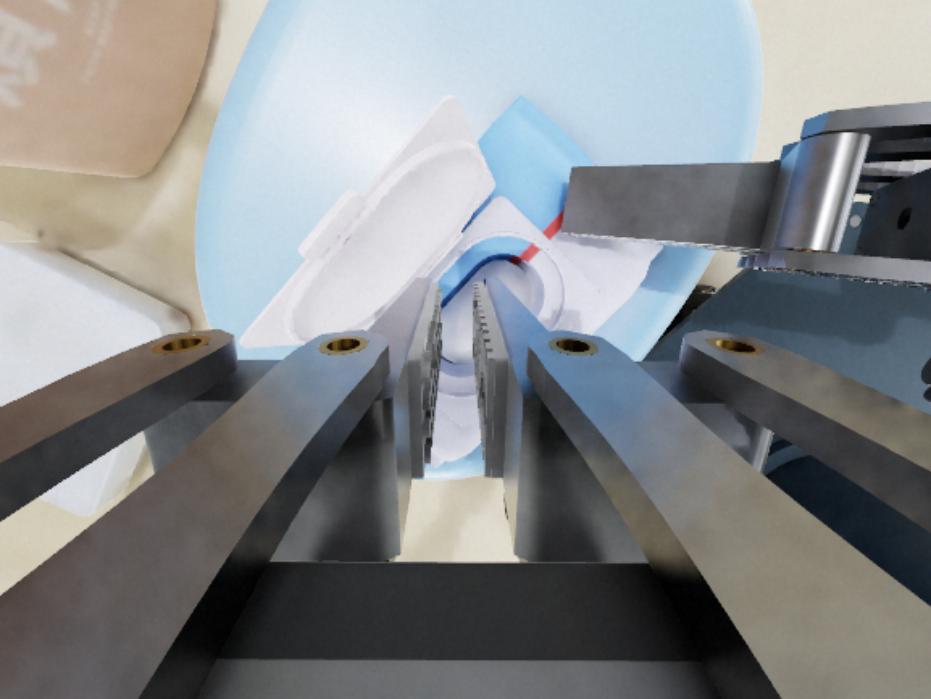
Input: How much more must the gripper move forward for its fingers to be level with pixel (547,104)?
(a) 21.0 cm
(b) 10.0 cm
(c) 4.8 cm
Output: (b)
Input: How far is pixel (580,15) from where the picture was taken?
(a) 8.9 cm
(b) 17.0 cm
(c) 4.7 cm
Output: (b)
Input: For alignment with pixel (580,15), how should the TCP move sideways and vertically in the tool frame?
(a) 5.7 cm to the left, then 11.7 cm down
(b) 5.7 cm to the right, then 11.7 cm down
(c) 5.7 cm to the left, then 11.7 cm up
(d) 5.7 cm to the right, then 11.7 cm up
Output: (d)
Input: What left-right and up-down translation of the end effector aligns it with pixel (547,104), leaving depth alone?
(a) 4.5 cm to the left, then 7.9 cm down
(b) 4.5 cm to the left, then 7.9 cm up
(c) 4.5 cm to the right, then 7.9 cm up
(d) 4.5 cm to the right, then 7.9 cm down
Output: (c)
